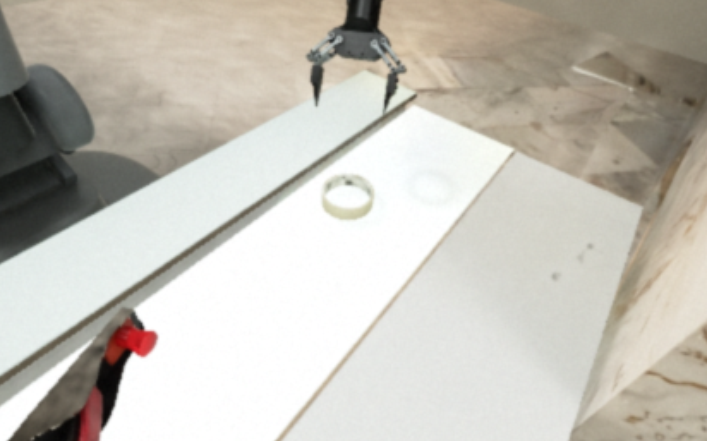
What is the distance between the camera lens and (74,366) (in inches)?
16.83

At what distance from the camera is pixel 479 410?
462 mm

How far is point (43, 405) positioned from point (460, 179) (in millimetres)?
619

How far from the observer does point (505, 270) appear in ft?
1.946

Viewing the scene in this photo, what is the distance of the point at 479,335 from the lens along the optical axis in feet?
1.715

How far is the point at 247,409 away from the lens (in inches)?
18.07

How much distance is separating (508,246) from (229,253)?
413mm

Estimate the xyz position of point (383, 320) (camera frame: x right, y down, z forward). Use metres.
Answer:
(0.044, 0.124, 0.534)

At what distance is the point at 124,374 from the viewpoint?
48.0cm

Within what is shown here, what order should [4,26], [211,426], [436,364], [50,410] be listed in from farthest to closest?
1. [4,26]
2. [436,364]
3. [211,426]
4. [50,410]

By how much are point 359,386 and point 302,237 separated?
230mm

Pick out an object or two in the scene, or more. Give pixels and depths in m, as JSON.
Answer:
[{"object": "grey hand plane", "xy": [69, 404], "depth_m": 0.404}, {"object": "beige tape roll", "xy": [357, 210], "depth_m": 0.635}]

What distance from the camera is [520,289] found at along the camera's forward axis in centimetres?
57.2

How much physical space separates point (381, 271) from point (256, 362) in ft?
0.647

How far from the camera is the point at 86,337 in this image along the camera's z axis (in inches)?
21.65

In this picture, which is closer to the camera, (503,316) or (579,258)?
(503,316)

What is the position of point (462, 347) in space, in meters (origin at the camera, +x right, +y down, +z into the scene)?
(0.139, 0.153, 0.511)

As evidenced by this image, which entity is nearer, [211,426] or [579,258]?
[211,426]
